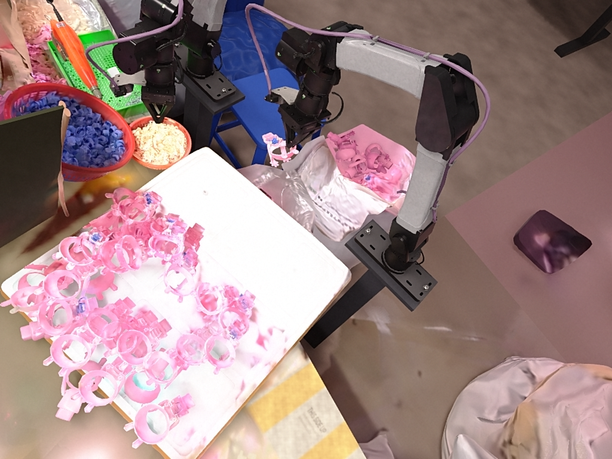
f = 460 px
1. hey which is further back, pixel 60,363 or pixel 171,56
Pixel 171,56
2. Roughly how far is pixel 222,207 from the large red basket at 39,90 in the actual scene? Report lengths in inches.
Around 16.5 in
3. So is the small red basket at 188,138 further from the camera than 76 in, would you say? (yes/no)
No
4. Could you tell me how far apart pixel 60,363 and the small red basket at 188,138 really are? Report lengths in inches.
Around 20.9 in
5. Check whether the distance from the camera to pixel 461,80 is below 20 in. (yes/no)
No
